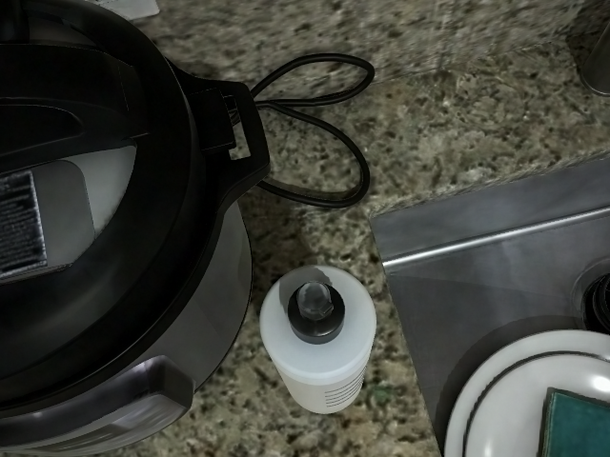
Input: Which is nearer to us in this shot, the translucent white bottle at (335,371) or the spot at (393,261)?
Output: the translucent white bottle at (335,371)
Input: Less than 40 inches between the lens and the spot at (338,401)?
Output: yes
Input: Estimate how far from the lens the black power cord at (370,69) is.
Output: 20.7 inches
